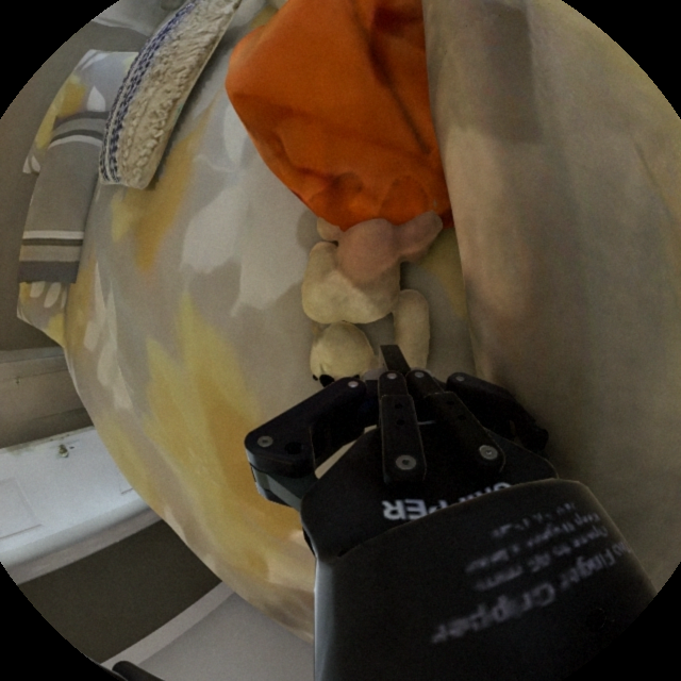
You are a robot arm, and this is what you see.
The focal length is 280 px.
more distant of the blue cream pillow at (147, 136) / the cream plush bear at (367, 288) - The blue cream pillow.
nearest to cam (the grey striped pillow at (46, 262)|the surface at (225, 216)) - The surface at (225, 216).
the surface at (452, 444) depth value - 81 millimeters.
